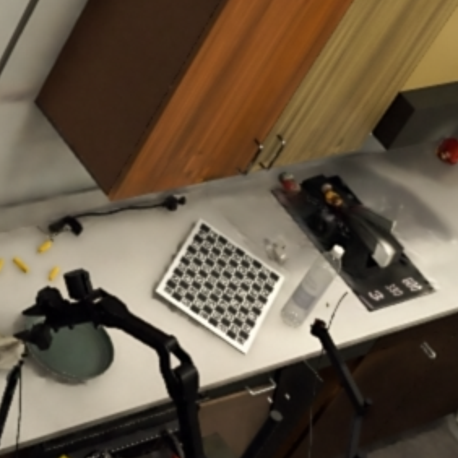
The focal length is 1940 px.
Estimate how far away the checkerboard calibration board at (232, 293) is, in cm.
538.5
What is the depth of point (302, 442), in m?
5.98
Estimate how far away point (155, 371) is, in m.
5.06
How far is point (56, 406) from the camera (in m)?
4.82
